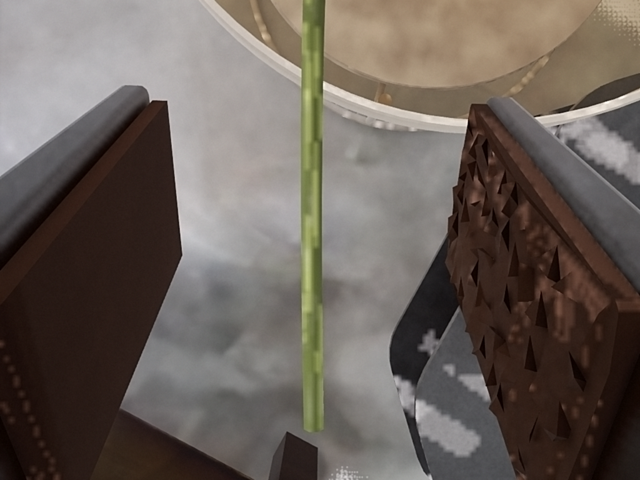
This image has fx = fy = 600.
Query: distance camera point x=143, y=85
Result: I'd estimate 0.908 m.
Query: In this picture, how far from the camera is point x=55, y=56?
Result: 0.907 m.
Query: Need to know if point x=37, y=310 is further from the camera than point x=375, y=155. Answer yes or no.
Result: no
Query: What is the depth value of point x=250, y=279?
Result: 0.922 m.
